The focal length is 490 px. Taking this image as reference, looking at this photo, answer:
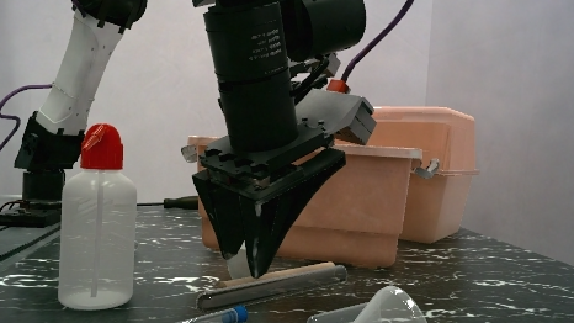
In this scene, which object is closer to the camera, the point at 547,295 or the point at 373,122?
the point at 373,122

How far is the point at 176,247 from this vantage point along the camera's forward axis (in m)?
0.648

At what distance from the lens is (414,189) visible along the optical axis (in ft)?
2.527

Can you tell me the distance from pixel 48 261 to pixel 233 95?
322 mm

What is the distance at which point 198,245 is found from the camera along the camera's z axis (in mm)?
665

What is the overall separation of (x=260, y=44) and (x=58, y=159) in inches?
22.76

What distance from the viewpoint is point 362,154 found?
563 mm

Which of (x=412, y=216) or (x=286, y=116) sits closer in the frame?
(x=286, y=116)

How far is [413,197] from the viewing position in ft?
2.538

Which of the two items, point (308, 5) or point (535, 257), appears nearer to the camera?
point (308, 5)

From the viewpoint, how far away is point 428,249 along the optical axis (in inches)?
28.94

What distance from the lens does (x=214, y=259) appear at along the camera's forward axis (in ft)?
1.943

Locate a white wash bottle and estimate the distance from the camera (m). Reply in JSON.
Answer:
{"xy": [105, 250], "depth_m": 0.391}

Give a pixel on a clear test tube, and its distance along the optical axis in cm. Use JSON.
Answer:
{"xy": [350, 314], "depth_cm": 39.5}

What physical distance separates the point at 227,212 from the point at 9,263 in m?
0.307

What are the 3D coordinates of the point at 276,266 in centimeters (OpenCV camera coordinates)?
(-1.2, 12.4, 57.4)

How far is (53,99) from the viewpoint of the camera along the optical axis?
0.771 meters

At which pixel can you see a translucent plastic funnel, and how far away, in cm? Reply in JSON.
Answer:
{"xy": [396, 319], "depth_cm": 27.9}

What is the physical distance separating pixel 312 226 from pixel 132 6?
0.441 metres

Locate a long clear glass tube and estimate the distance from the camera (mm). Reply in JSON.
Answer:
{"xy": [282, 289], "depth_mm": 447}

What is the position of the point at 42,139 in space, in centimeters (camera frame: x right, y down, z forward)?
(-38.5, -3.4, 77.1)
